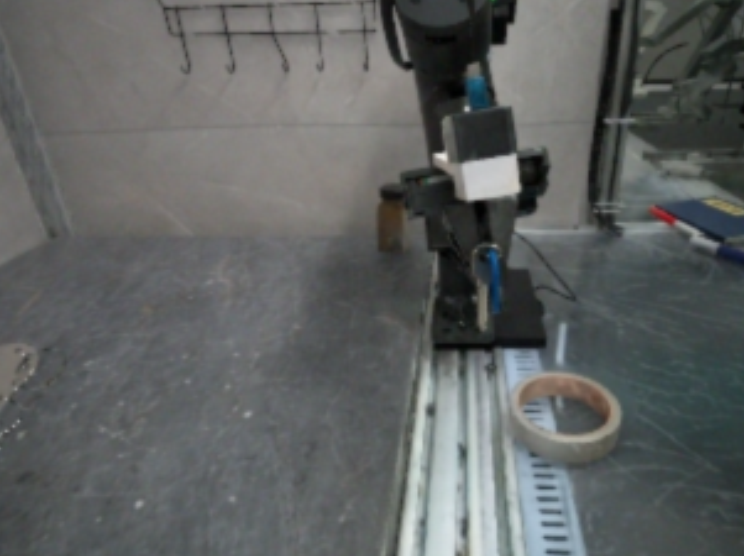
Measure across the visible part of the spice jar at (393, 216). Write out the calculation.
Physical span: about 11.3 cm
Opposite edges: (393, 182), (393, 254)
Span in pixels = 254 - 182 = 72 px
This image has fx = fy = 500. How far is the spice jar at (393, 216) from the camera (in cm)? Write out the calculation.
Depth = focal length * physical span / span in pixels = 500 * 11.3 / 72 = 78.5 cm
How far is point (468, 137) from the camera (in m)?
0.25
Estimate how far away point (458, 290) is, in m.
0.60
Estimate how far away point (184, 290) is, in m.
0.72
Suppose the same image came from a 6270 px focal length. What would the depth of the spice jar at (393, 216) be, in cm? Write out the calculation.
Depth = focal length * physical span / span in pixels = 6270 * 11.3 / 72 = 984.0 cm
